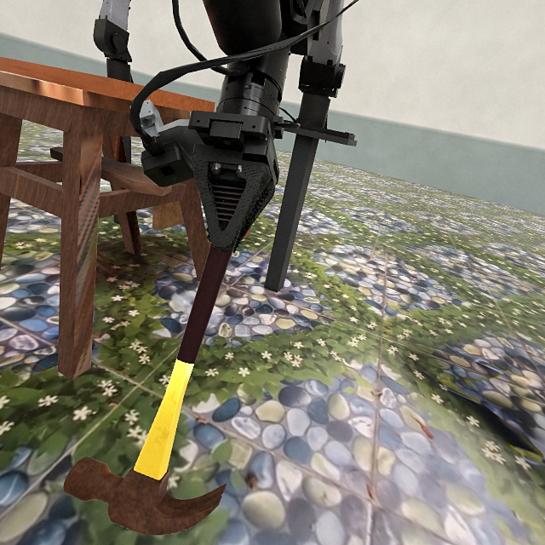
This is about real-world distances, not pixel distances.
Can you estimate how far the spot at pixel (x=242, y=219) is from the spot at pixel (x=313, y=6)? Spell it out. twenty-one centimetres
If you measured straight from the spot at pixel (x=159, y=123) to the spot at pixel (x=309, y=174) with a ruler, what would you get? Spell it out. fifty-one centimetres
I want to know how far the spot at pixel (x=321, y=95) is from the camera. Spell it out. sixty-four centimetres
